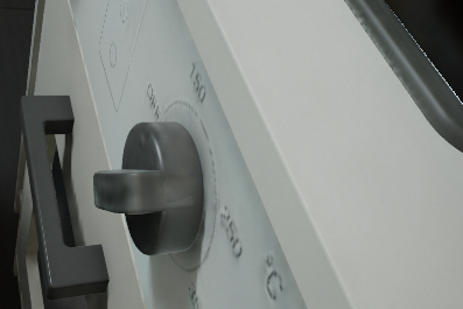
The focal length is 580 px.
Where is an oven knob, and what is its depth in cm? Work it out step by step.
Location: (172, 213)
Endpoints: (148, 121), (148, 255)
Apparent size = 255 - 121 = 134 px
Actual size: about 3.9 cm
Distance = focal length * actual size / apparent size = 580 * 3.9 / 134 = 16.9 cm
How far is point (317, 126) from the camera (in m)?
0.114
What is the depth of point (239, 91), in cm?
11.9
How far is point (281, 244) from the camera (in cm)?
10.6
